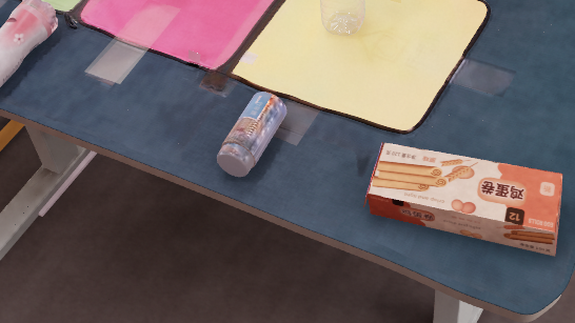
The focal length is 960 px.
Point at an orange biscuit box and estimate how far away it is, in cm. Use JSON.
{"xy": [526, 194], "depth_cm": 116.4}
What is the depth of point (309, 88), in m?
1.38
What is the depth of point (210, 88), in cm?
140.9
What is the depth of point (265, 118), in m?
1.30
